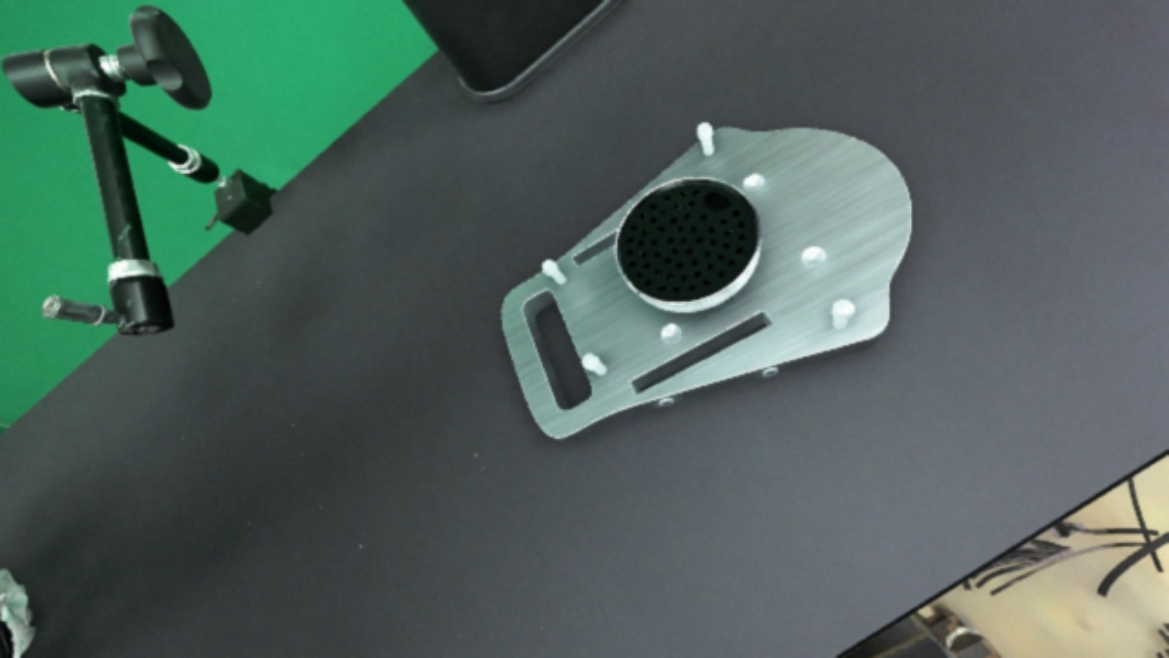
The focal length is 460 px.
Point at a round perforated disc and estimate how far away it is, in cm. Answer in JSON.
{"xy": [691, 189], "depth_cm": 29.7}
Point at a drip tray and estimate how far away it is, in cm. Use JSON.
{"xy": [742, 280], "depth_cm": 26.5}
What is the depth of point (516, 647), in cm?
29.5
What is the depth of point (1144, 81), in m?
0.27
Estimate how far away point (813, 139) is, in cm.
31.4
